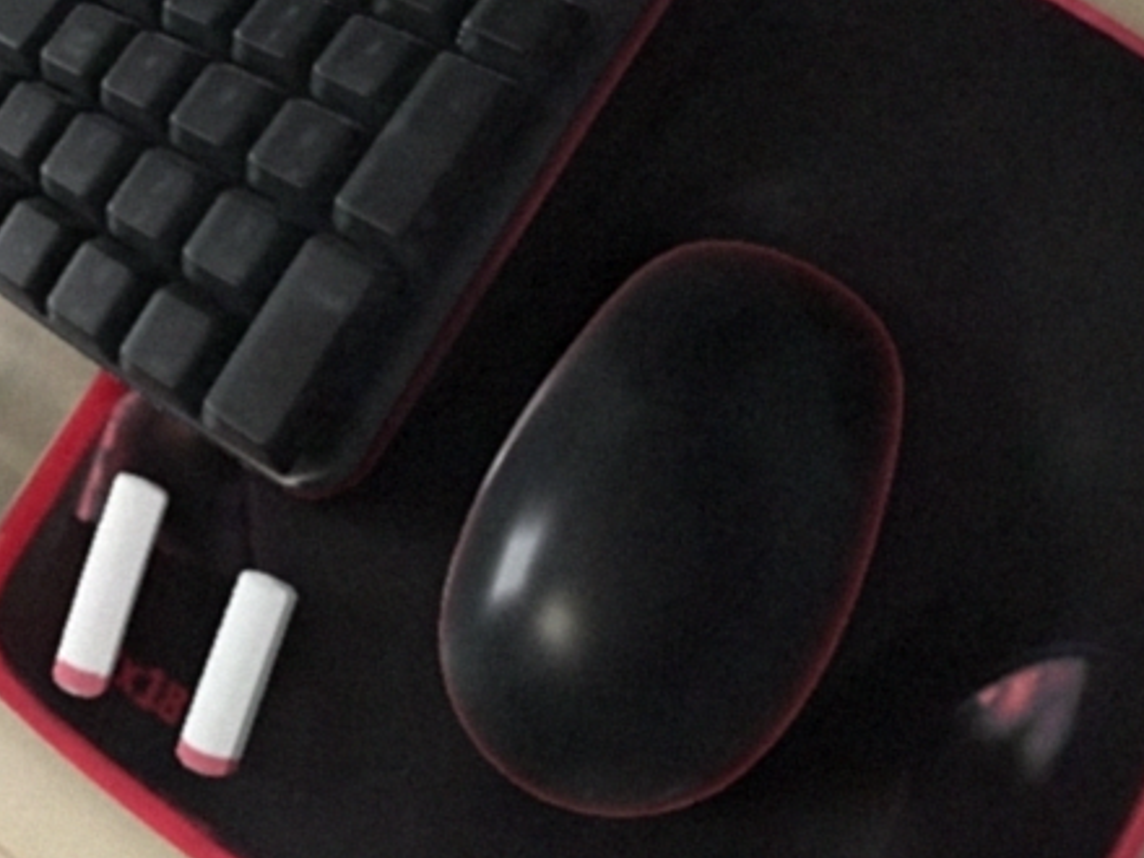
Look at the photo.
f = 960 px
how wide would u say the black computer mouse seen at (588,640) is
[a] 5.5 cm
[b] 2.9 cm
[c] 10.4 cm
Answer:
a
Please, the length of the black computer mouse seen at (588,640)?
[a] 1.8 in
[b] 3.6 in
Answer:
b
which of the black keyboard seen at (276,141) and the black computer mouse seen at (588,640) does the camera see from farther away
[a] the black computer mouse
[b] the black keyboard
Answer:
b
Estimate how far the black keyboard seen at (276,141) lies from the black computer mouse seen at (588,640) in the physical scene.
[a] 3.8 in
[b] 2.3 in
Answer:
a
